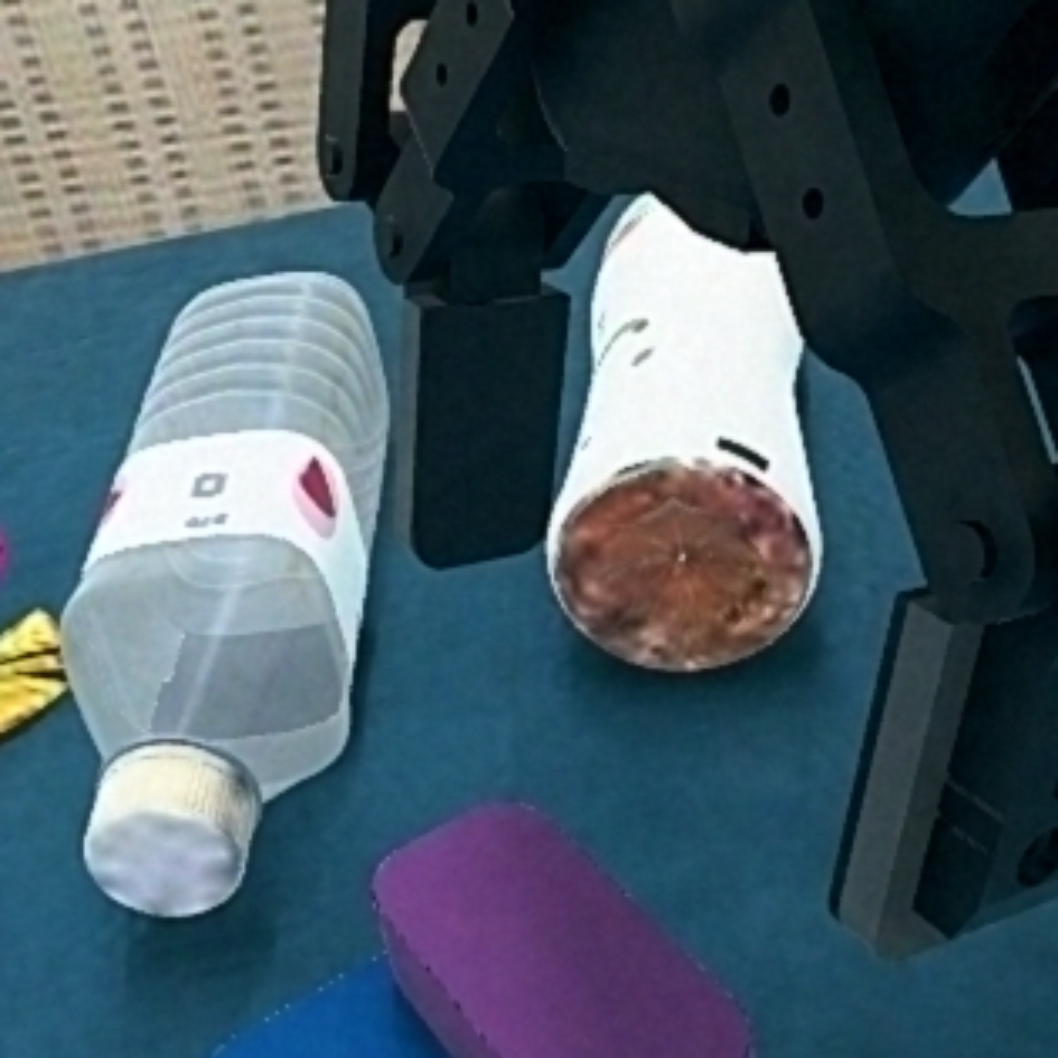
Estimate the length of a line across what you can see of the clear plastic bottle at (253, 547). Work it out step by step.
Real span ≈ 7.1 cm
Endpoints: (101, 527), (369, 563)
Apparent span = √((369 - 101)² + (563 - 527)²) = 270 px
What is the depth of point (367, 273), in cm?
59.9
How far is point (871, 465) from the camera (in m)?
0.43
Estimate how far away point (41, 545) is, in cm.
47.2
